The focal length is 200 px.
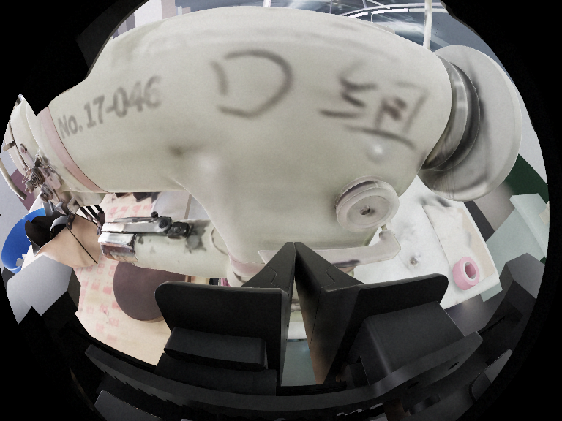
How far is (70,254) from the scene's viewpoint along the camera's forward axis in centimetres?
28.0

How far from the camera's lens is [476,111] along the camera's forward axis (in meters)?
0.067

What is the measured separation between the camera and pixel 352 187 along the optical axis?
0.110 meters

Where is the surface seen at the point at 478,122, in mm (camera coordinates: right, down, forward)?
(123, -55, 69)

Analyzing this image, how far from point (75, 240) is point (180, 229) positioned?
1.145ft

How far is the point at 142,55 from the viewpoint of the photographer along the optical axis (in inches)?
2.28

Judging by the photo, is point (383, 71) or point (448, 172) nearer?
point (383, 71)

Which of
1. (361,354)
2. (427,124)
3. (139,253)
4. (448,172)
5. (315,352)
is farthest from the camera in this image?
(139,253)

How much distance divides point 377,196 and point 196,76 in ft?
0.376

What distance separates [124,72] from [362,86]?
4.68 inches

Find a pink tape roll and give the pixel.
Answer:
(470, 265)

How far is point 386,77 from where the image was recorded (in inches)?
2.72

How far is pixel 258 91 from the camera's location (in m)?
0.077

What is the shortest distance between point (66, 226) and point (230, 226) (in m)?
0.456

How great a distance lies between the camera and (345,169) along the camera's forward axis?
0.107 m

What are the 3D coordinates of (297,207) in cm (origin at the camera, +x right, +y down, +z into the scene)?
(1.1, -0.2, 12.9)

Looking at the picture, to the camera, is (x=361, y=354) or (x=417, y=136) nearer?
(x=361, y=354)

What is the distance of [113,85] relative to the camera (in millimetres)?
63
